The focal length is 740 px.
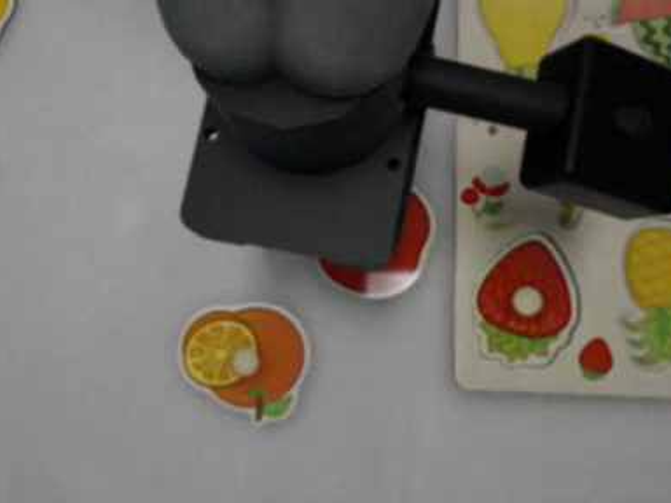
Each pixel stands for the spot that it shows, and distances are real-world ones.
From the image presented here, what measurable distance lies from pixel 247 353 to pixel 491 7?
0.210m

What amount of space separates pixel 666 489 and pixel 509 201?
146 millimetres

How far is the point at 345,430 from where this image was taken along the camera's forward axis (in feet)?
1.149

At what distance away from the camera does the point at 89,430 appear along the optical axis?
0.360 metres

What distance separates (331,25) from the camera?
0.510 ft

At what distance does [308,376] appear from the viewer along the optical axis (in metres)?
0.356

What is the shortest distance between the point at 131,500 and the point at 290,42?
269 millimetres

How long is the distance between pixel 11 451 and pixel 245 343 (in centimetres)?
13.0

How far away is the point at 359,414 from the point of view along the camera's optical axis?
351 mm

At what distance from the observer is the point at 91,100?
0.387 m

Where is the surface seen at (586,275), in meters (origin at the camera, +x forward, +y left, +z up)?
(0.347, -0.116, -0.011)

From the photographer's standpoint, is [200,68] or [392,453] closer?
[200,68]

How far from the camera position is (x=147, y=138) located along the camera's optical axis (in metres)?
0.381

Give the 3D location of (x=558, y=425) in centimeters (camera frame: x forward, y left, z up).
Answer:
(34.3, -10.2, -8.0)

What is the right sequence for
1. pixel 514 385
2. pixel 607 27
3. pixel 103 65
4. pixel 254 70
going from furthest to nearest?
1. pixel 103 65
2. pixel 607 27
3. pixel 514 385
4. pixel 254 70

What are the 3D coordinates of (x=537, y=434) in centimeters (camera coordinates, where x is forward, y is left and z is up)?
(34.4, -9.2, -8.4)

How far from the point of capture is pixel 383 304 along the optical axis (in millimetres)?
358

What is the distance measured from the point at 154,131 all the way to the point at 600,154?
24.7 centimetres

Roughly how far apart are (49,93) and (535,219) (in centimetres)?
25.9

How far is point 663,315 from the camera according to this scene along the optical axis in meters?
0.344

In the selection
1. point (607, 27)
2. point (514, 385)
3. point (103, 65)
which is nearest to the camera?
point (514, 385)

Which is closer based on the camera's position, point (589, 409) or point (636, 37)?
point (589, 409)

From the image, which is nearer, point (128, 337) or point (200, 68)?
point (200, 68)
